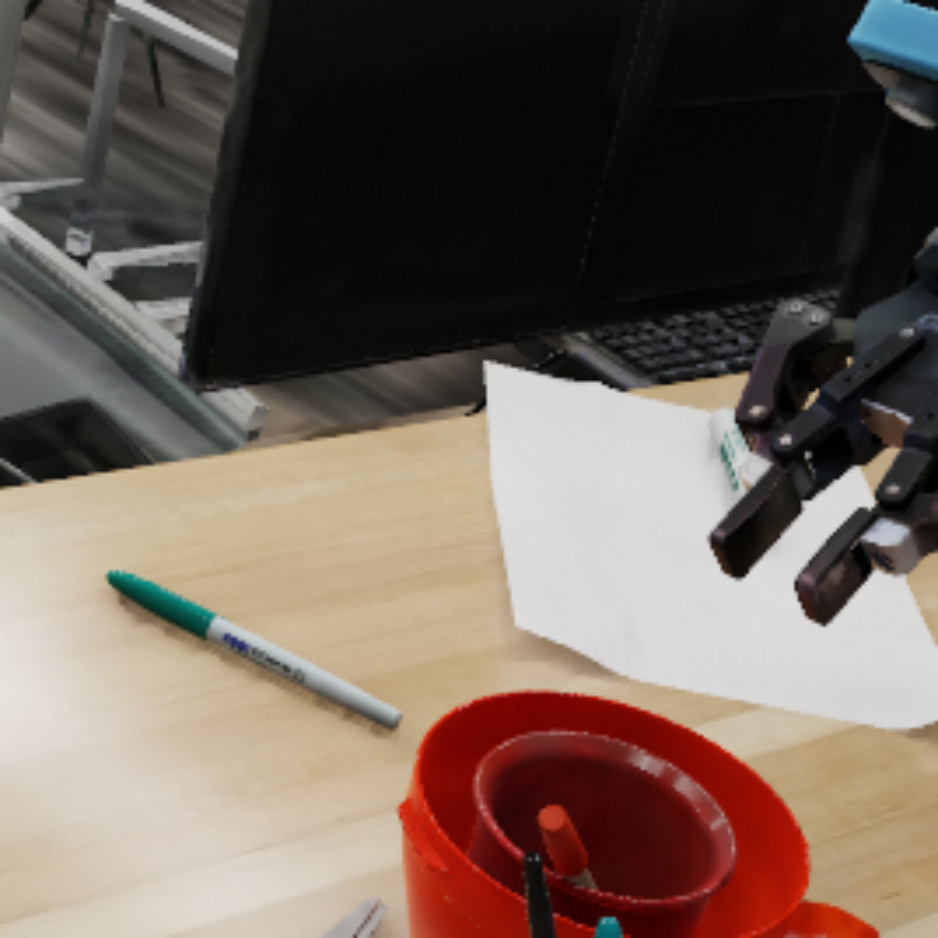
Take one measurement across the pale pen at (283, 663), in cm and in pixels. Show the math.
True size: about 8.9 cm
Edge pixels: (210, 627), (398, 721)
Size in the image = sqrt((398 - 210)^2 + (721 - 627)^2) = 210 px
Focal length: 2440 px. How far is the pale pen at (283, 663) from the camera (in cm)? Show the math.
Distance from the camera = focal length * true size / size in the image = 2440 * 8.9 / 210 = 103.4 cm
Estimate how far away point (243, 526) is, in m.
1.11
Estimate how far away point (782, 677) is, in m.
1.09
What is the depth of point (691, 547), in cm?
118.6
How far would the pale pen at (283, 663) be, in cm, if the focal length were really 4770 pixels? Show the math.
Distance from the camera = focal length * true size / size in the image = 4770 * 8.9 / 210 = 202.2 cm
